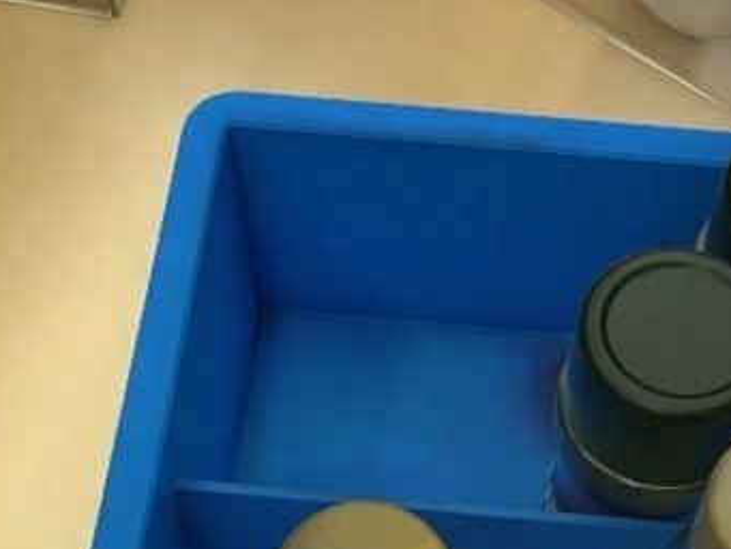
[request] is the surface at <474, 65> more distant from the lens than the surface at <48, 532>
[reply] yes
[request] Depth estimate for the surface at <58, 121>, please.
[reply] 47.2 cm
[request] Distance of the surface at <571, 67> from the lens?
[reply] 48.0 cm
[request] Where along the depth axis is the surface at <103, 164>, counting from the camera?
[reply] 46.4 cm
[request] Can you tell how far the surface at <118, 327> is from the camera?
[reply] 43.3 cm
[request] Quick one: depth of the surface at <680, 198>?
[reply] 36.6 cm
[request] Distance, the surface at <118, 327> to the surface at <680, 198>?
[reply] 15.7 cm
